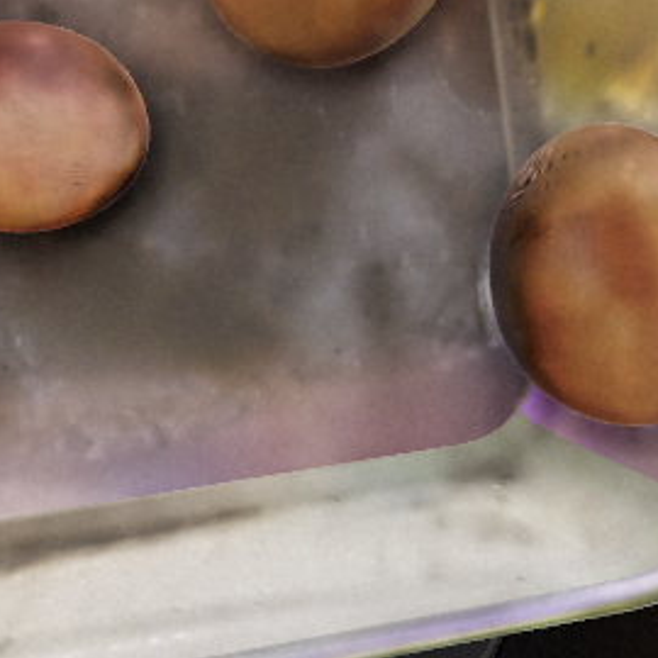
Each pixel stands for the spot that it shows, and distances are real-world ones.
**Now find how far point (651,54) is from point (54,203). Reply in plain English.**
Straight line: 170 mm.

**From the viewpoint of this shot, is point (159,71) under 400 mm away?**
yes

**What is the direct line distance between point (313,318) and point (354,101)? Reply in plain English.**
Estimated: 72 mm.

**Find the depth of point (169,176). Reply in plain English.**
Roughly 226 mm.

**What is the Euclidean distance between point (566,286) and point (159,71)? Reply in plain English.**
It's about 142 mm.

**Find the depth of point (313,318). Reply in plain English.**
Around 234 mm.

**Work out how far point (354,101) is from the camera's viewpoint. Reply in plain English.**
Around 236 mm.

